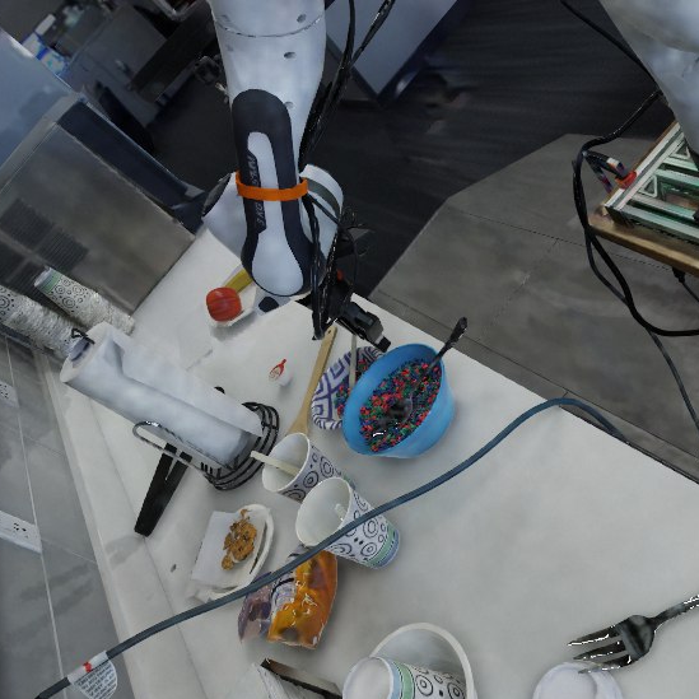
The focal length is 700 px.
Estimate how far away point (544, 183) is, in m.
2.673
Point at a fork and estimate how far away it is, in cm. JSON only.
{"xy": [635, 639], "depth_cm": 64.8}
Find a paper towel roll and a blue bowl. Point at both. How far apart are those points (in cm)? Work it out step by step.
Paper towel roll: pixel (110, 372), depth ≈ 101.6 cm
Blue bowl: pixel (350, 419), depth ≈ 100.4 cm
Offset across the image ≈ 35.6 cm
Depth offset = 101.6 − 100.4 = 1.2 cm
Straight-line distance = √(offset across the image² + depth offset²) = √(35.6² + 1.2²) = 35.6 cm
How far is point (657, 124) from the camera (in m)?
2.465
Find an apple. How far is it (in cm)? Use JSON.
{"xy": [220, 308], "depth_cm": 150.3}
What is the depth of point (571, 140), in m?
2.725
